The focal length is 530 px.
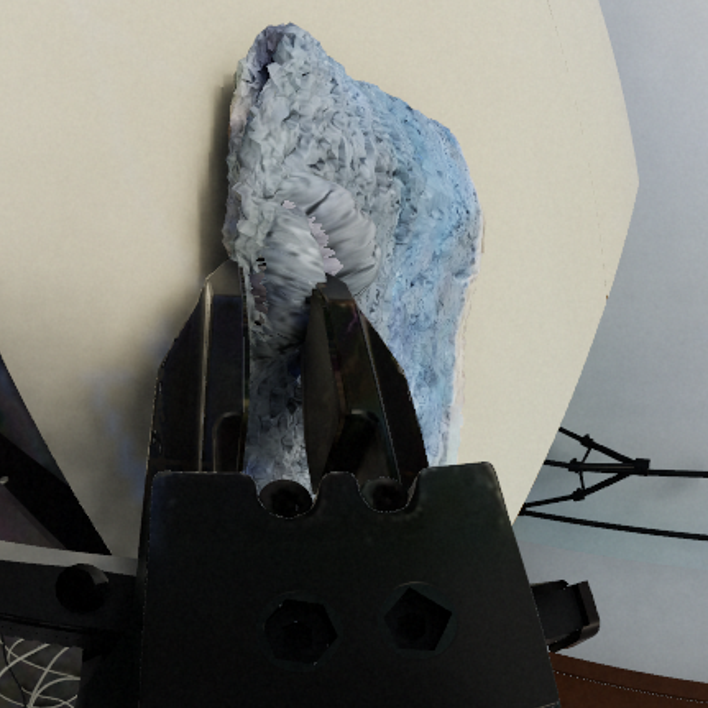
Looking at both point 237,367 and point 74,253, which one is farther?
point 74,253

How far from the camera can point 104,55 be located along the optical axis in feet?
0.353

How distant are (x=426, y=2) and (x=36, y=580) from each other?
0.971 ft

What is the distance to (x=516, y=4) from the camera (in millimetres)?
373

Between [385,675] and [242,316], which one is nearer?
[385,675]

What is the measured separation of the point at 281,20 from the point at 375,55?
0.058 m

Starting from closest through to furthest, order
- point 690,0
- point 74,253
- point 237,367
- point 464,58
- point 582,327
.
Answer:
point 237,367, point 74,253, point 464,58, point 582,327, point 690,0

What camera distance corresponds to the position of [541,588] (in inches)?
3.34

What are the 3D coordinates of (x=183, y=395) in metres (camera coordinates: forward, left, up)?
(0.082, 0.027, -0.007)

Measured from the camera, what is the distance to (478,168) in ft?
0.937

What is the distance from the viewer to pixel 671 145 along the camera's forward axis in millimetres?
1236

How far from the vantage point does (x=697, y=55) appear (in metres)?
1.061

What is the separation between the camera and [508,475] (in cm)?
34.9

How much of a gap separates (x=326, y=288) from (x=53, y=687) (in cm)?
115.1

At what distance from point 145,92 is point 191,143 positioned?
0.020m

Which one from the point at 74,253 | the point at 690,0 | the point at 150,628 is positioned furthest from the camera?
the point at 690,0

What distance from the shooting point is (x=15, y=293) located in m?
0.098

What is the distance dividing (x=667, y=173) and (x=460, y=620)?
161.0 cm

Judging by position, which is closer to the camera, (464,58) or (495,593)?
(495,593)

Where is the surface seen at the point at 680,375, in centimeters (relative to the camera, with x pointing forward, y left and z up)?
(155.1, -108.6, -10.0)

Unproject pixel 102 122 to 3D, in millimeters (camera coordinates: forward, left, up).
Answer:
(110, 60, 56)

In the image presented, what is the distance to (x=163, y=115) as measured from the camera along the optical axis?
0.407 ft

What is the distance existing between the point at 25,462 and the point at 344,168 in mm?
571
